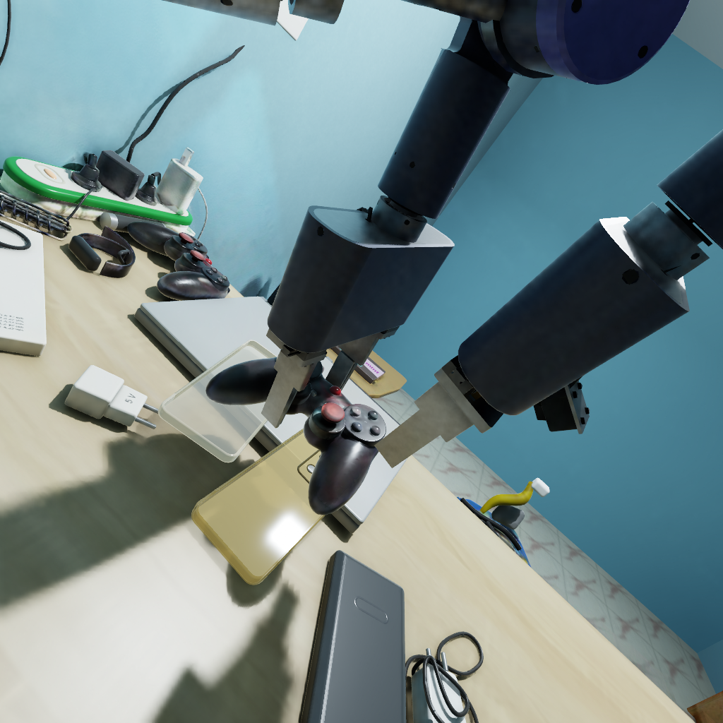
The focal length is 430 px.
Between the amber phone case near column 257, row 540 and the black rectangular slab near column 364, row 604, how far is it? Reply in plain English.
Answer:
It comes to 105 millimeters.
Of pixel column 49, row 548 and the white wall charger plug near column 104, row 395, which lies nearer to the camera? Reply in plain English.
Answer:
It looks like pixel column 49, row 548 is nearer.
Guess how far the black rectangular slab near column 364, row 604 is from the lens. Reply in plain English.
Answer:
About 362 millimeters.
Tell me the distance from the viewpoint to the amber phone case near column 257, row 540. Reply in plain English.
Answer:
It's roughly 356 millimeters from the lens.
